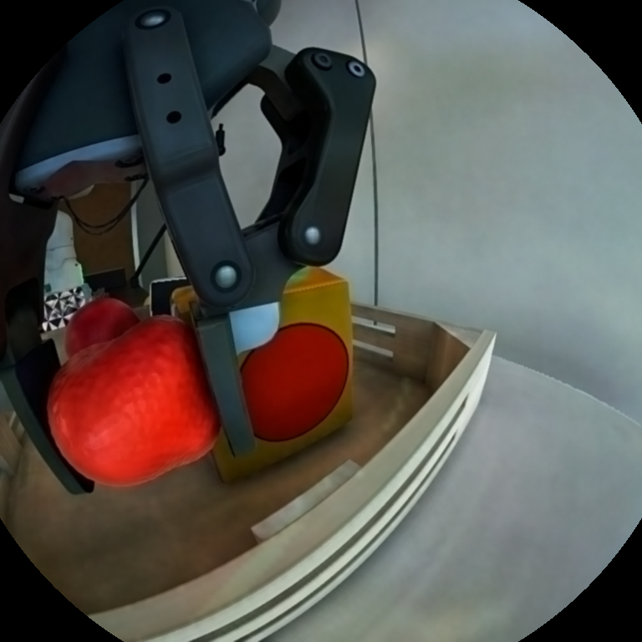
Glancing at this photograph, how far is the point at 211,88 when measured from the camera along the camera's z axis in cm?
3.4

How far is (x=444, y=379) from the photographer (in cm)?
14.9

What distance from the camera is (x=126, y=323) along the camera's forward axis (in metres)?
0.17

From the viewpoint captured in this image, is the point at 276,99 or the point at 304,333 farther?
the point at 304,333

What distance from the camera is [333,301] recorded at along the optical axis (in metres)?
0.11

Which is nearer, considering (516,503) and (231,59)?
(231,59)

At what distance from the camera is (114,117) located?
2.6 cm

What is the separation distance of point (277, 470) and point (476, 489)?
97mm

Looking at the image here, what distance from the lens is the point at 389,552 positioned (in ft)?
0.23

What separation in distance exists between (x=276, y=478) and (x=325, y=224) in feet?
0.35

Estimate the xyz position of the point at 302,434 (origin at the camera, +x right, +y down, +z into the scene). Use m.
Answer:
(-0.009, 0.054, 0.115)

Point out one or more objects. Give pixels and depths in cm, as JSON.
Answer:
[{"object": "red strawberry", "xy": [140, 433], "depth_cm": 3.4}]

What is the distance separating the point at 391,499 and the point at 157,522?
0.10 metres

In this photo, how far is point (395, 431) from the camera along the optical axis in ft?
0.43

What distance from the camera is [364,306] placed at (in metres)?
0.20

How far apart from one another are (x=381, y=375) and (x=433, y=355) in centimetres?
4.5

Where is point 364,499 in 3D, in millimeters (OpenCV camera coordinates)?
(9, 39, 47)

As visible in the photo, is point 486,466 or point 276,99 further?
point 486,466
